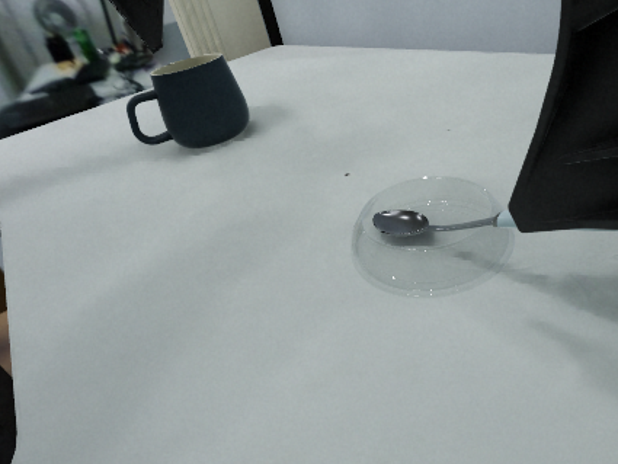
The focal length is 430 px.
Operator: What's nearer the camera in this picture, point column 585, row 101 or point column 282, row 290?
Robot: Point column 585, row 101 is nearer the lens.
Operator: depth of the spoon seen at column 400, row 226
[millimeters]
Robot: Roughly 264 mm from the viewpoint.
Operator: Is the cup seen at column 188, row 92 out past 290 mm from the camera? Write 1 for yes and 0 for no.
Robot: 1
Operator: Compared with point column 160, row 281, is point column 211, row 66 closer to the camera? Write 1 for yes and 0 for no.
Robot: 0
